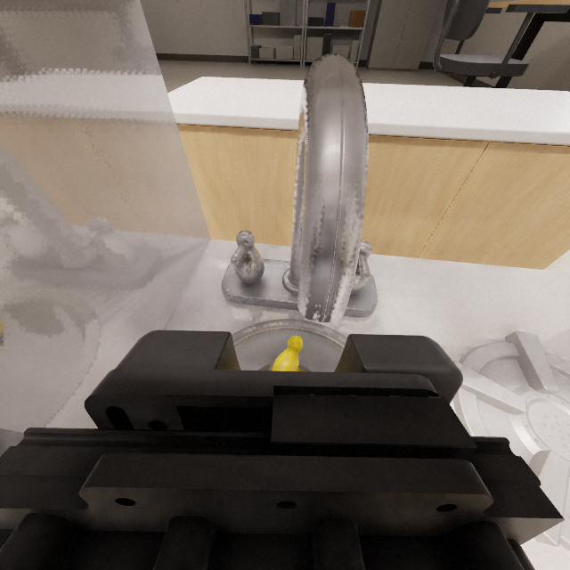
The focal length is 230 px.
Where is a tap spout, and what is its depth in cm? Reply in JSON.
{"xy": [322, 102], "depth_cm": 6.0}
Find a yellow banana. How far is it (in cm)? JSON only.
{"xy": [291, 353], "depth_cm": 15.0}
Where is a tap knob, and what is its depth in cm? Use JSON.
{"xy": [248, 263], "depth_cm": 20.0}
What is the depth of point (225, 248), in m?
0.27
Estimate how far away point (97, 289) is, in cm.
13.3
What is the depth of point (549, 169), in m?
0.57
